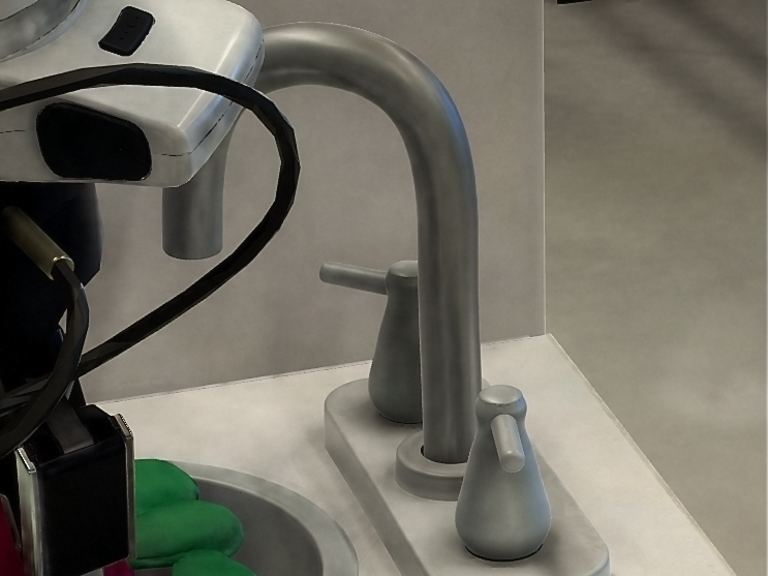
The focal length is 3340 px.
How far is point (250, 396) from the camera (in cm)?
116.7
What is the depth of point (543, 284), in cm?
119.0
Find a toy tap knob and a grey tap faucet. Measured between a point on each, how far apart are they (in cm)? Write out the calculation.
Toy tap knob: pixel (511, 532), depth: about 101.4 cm
Grey tap faucet: pixel (435, 164), depth: about 101.6 cm
Gap across the image: about 11.4 cm
Depth gap = 101.6 - 101.4 = 0.2 cm
Straight-line distance = sqrt(gap across the image^2 + depth gap^2) = sqrt(11.4^2 + 0.2^2) = 11.4 cm
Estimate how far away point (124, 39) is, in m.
0.903
